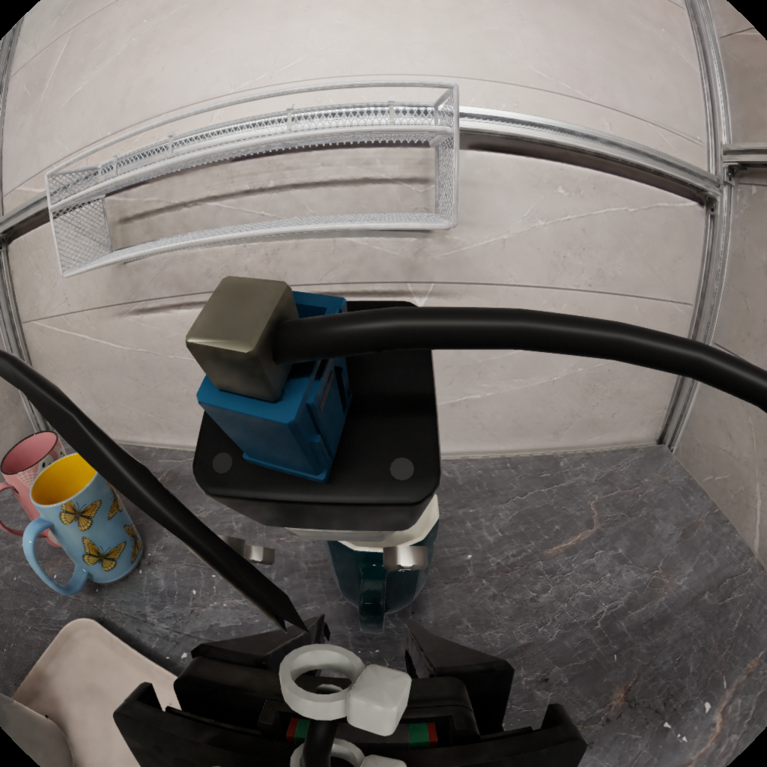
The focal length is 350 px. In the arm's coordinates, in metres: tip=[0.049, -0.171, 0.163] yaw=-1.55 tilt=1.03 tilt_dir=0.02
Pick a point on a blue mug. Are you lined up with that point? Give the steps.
Blue mug: at (92, 547)
Where the gripper would land if lowered vertically: (373, 696)
Offset right in the image: about -0.260 m
Offset up in the image: about 0.067 m
Image right, in the arm's axes = (cos(yaw), sin(yaw)) = (cos(-1.55), sin(-1.55)) = (0.021, -1.000)
Image up, in the arm's axes = (-sin(yaw), cos(yaw)) = (1.000, 0.021)
Move = offset right * image right + offset up * image up = -0.260 * (0.021, -1.000) + 0.067 * (1.000, 0.021) = (0.062, 0.261) m
Goal = tip + move = (0.049, -0.171) + (0.062, 0.261) = (0.111, 0.090) m
Length of the move = sqrt(0.062^2 + 0.261^2) = 0.268 m
Lined up (within 0.02 m)? 0.268 >= 0.02, so no
